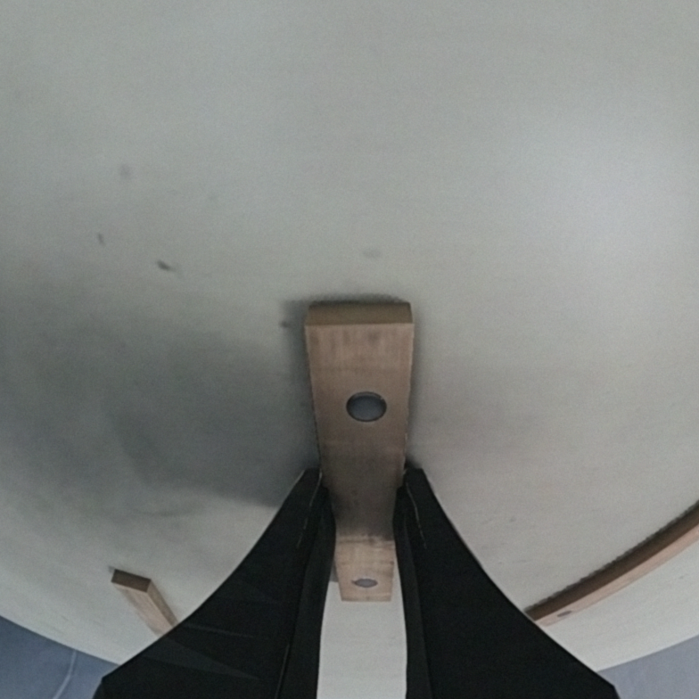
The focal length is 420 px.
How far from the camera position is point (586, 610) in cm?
16.3

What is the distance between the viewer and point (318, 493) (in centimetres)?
8.4

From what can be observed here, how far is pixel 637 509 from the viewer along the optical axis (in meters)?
0.107

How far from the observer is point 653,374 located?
0.249 ft

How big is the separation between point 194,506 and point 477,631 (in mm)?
87

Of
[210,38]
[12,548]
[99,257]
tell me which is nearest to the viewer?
[210,38]

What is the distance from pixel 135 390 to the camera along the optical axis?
0.275 ft

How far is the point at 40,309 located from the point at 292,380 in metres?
0.058

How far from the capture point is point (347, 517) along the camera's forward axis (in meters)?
0.094

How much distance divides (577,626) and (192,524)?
0.722 ft

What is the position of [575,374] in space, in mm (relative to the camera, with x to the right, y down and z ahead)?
(46, 5, 77)

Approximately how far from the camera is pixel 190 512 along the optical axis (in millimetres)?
110

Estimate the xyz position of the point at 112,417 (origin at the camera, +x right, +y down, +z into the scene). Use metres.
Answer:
(-0.058, 0.017, 0.090)

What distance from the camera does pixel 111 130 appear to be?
5.4 cm

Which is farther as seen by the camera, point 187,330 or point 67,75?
point 187,330

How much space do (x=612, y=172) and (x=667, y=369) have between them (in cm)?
4.9

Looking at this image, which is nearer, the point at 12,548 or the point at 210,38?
the point at 210,38

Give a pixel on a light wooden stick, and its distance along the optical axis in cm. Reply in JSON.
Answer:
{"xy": [366, 441], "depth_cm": 7.8}
